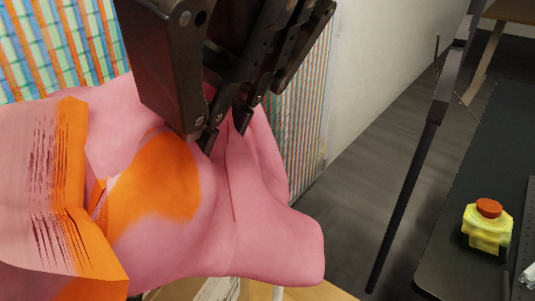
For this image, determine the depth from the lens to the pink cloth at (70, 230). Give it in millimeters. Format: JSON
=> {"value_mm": 109}
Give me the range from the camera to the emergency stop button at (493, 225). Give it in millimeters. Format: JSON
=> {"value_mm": 707}
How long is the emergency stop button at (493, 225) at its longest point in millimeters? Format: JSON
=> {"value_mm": 120}
